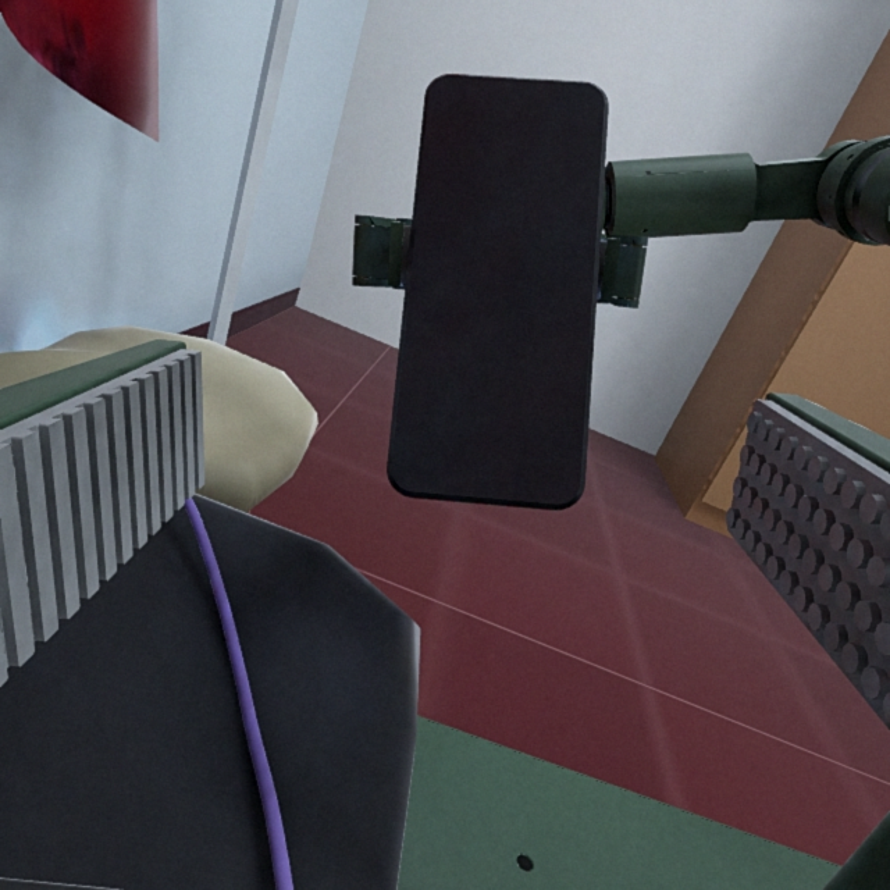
Q1. Say the move that gets the fingers lined up with the purple wire hanger. Use a full sentence.
A1. Along its own axes, the gripper should go toward the purple wire hanger by 2.9 inches to the left and 6.7 inches down.

Q2. In a straight line, how far is the phone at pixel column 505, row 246 from the fingertips? Use a full sentence.
A2. The Euclidean distance from the gripper fingertips to the phone is 6.0 inches.

Q3. does the gripper need to shift left to line up with the spot at pixel column 333, row 556
A3. yes

Q4. What would it take, sideways and vertically, for the arm to point at the spot at pixel column 373, row 744? Use a full sentence.
A4. The lateral and vertical move bringing the gripper in line with the spot at pixel column 373, row 744 is 1.7 inches to the left and 7.6 inches down.

Q5. Say how the jaws should travel, in their own frame, to arrive at the spot at pixel column 477, row 166. Use a full sentence.
A5. Expressed in the hand's own frame, the displacement to the spot at pixel column 477, row 166 is 0.1 inches to the right, 2.0 inches up and 6.5 inches forward.

Q6. What is the depth gap between the gripper fingertips and the purple wire hanger, along the approach direction only? Use a full sentence.
A6. The approach-axis offset between the TCP and the purple wire hanger is 3.5 inches.

